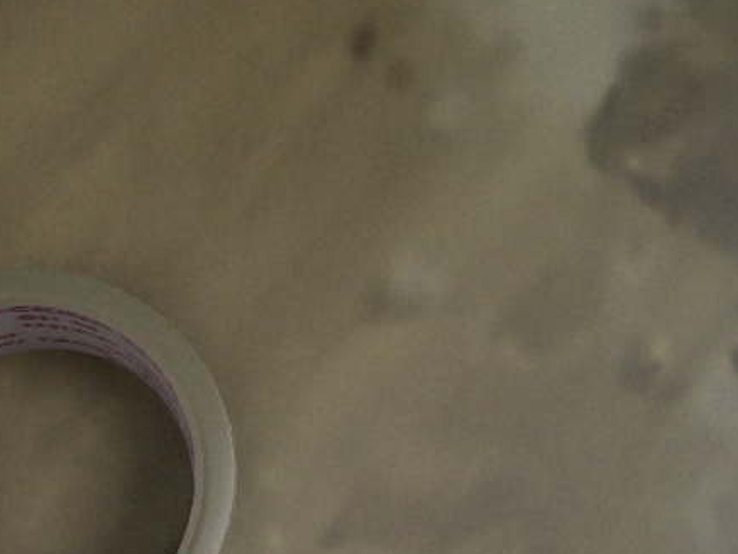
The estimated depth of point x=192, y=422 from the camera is 23.6 cm.
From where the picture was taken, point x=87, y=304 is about 24.0 cm away.
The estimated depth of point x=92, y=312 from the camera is 23.9 cm.
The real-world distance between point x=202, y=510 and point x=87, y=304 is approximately 5.2 cm.
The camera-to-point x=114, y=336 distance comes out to 24.8 cm.
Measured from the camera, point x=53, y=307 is 23.9 cm away.
